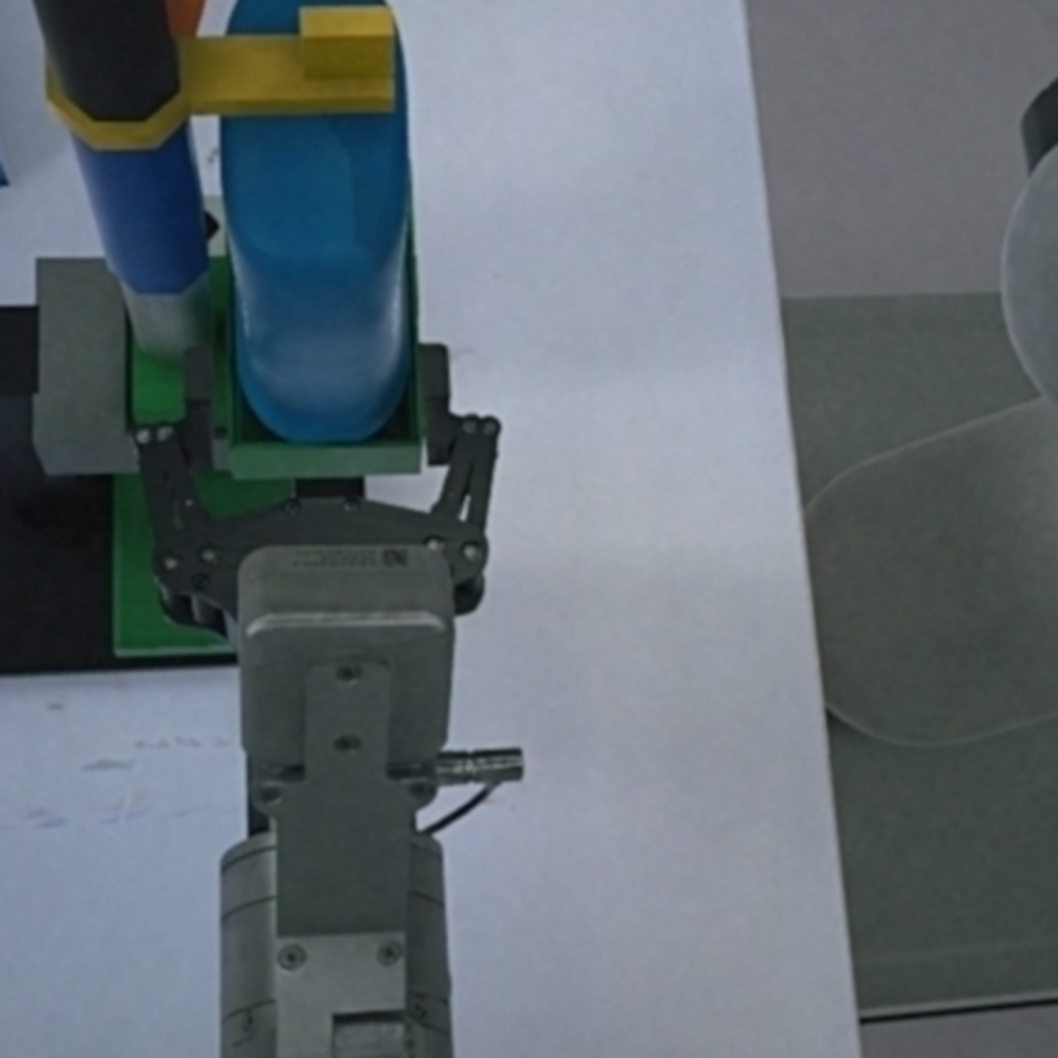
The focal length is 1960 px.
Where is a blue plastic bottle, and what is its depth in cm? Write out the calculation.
Position in the image: (343, 212)
Edge pixels: (228, 235), (406, 228)
Apparent size = sqrt((406 - 228)^2 + (235 - 228)^2) = 178 px
Real size ≈ 4.4 cm
Distance from the camera = focal length * real size / apparent size = 1960 * 4.4 / 178 = 48.4 cm
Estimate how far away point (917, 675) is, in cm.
109.9
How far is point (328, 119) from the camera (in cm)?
49.8
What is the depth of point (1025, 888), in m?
1.23
